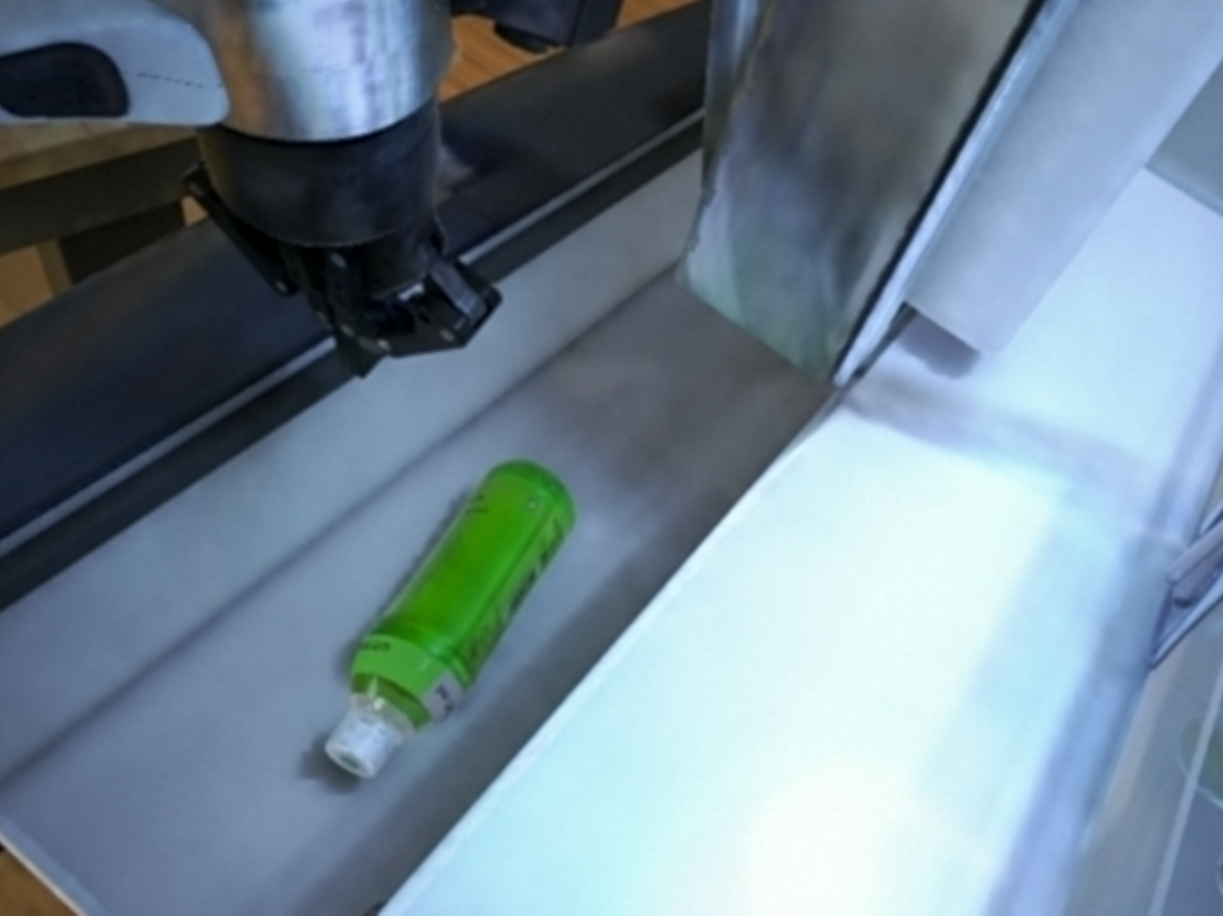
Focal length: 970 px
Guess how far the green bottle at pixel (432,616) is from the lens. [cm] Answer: Roughly 52.8 cm.
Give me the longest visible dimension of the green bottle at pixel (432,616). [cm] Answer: Approximately 17.4 cm.
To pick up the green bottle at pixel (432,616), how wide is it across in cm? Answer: Close to 6.2 cm.
